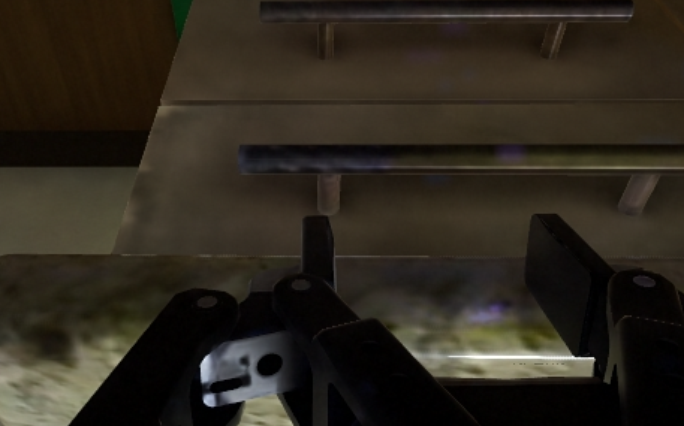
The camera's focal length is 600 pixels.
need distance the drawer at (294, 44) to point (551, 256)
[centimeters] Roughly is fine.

24 centimeters

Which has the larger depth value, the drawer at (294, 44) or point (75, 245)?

point (75, 245)

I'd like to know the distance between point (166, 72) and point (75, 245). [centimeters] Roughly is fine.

34 centimeters

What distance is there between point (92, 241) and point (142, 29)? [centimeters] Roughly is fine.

37 centimeters

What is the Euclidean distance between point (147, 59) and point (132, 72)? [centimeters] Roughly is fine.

4 centimeters

